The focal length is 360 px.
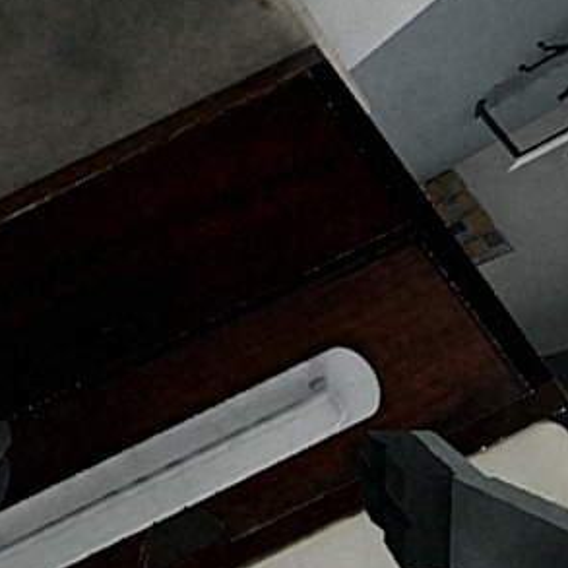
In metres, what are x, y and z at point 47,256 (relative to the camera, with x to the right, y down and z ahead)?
(-0.132, -0.017, 0.169)

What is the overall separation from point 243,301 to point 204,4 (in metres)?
0.134

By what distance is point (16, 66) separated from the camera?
106mm

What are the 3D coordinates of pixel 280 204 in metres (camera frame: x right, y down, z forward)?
(-0.008, -0.045, 0.188)

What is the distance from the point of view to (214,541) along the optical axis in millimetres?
171

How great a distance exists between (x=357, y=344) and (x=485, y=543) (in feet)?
0.366

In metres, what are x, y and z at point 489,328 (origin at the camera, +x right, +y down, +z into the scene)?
(0.082, 0.014, 0.195)

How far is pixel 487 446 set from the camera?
19.3 centimetres

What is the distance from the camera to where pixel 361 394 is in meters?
0.178

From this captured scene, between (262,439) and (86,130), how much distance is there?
16.4 centimetres

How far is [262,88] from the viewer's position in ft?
0.633

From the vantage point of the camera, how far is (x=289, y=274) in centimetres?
18.6

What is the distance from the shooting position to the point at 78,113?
0.145m

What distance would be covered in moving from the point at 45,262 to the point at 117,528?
125 millimetres

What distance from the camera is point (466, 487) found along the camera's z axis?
3.04 inches

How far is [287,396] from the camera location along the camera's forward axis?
17.4 centimetres
